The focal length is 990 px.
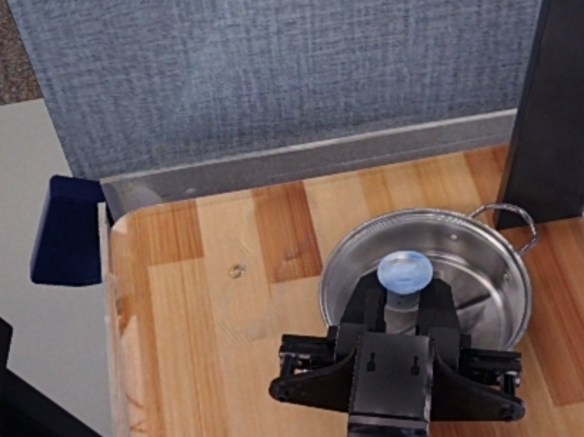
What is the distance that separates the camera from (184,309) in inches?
19.66

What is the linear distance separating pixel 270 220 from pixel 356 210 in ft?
0.152

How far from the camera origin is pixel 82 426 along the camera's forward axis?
0.612ft

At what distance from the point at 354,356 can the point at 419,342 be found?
27 millimetres

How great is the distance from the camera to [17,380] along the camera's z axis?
17.3 centimetres

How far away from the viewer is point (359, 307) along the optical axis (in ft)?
1.347

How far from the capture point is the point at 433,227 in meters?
0.493

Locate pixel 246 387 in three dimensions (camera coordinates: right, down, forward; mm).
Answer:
(-22, 81, 469)

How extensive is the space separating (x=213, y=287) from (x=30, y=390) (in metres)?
0.331

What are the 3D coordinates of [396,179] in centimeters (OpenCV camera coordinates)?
(5.7, -2.1, 54.1)

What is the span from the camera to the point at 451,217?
0.487 m

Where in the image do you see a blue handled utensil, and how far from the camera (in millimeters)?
[400,287], 401 millimeters

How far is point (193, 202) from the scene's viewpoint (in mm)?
543

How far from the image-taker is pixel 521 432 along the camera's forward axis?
44.3 cm

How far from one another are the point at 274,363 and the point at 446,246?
0.106 m
